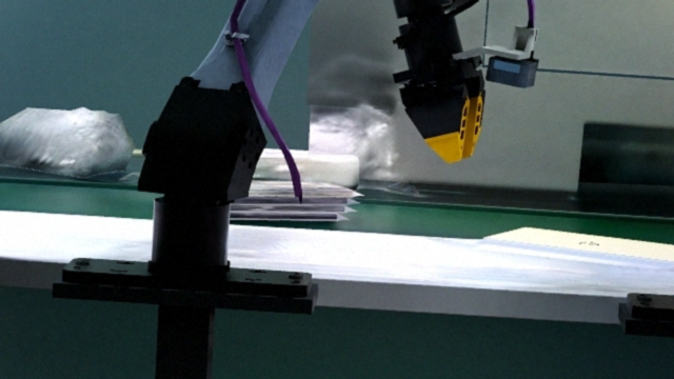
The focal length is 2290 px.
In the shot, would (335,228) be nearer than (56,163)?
Yes

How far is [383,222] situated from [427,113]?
19.2 centimetres

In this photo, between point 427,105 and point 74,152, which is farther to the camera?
point 74,152

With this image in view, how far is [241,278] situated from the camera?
1.85 m

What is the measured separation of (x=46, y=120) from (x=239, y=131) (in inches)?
33.47

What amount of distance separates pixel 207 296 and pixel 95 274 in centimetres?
9.3

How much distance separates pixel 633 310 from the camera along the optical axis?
1.83 m

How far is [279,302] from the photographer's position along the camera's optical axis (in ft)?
6.01

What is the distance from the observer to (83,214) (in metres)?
2.33

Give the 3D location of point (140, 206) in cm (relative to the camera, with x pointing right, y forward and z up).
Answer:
(-20.7, 240.8, -1.8)

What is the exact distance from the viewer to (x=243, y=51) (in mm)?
1907

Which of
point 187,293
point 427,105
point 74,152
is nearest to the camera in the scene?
point 187,293

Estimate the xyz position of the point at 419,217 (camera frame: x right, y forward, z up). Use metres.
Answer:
(0.089, 2.448, -0.030)

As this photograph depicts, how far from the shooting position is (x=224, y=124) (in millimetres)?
1845

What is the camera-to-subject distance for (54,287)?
1.84 metres

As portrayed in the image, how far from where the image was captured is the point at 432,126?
2237 mm

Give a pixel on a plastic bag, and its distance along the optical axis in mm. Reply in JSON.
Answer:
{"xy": [101, 137], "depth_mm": 2641}

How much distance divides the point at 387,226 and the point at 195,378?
536 millimetres
